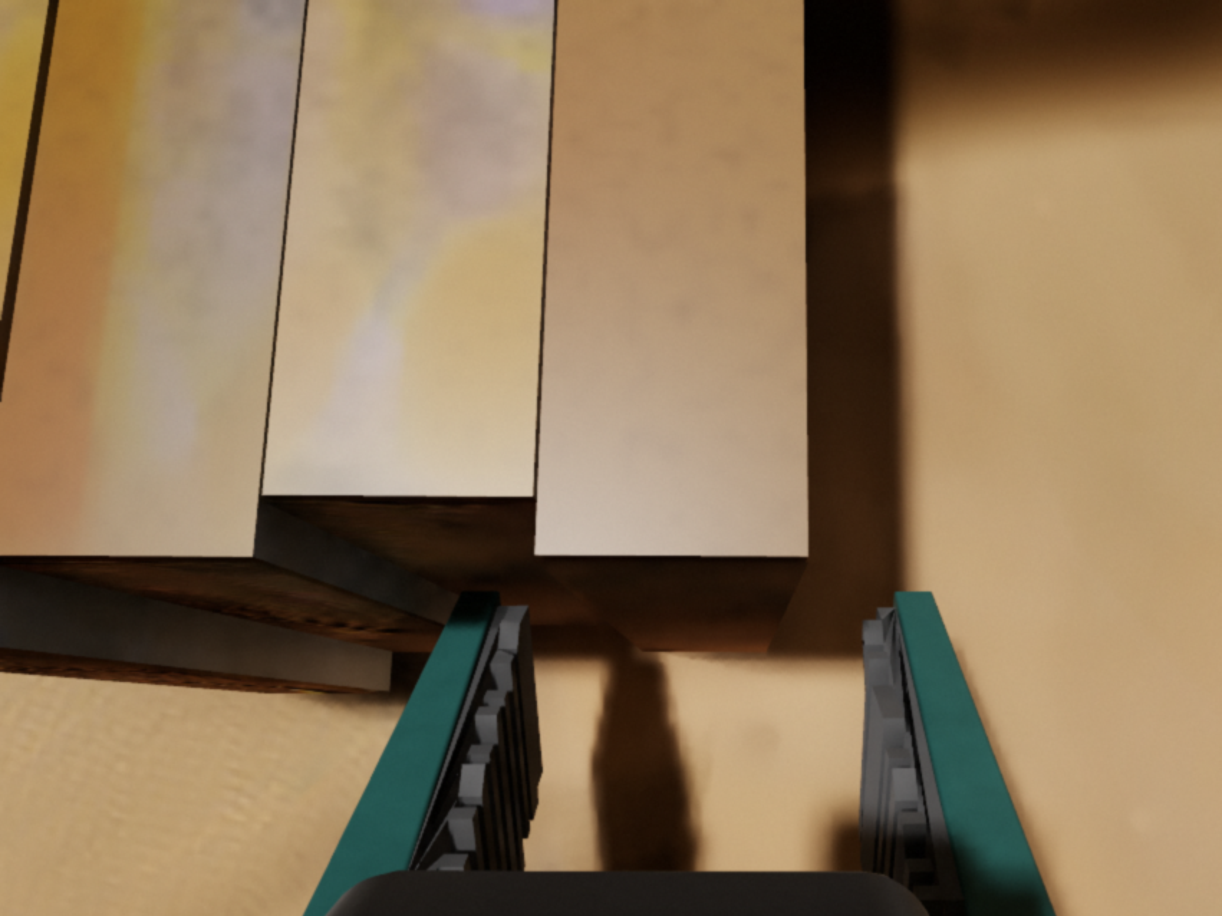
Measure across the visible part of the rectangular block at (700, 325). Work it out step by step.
Real size ≈ 1.9 cm
Edge pixels: (544, 325), (805, 325)
Size in the image = 805 - 544 = 261 px
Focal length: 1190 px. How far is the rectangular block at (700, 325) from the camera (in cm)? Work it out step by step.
Depth = focal length * real size / size in the image = 1190 * 1.9 / 261 = 8.7 cm
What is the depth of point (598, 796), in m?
0.179
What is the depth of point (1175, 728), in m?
0.182
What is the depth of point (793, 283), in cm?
8.7
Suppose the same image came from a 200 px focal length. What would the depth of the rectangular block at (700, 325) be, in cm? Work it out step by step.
Depth = focal length * real size / size in the image = 200 * 1.9 / 261 = 1.5 cm
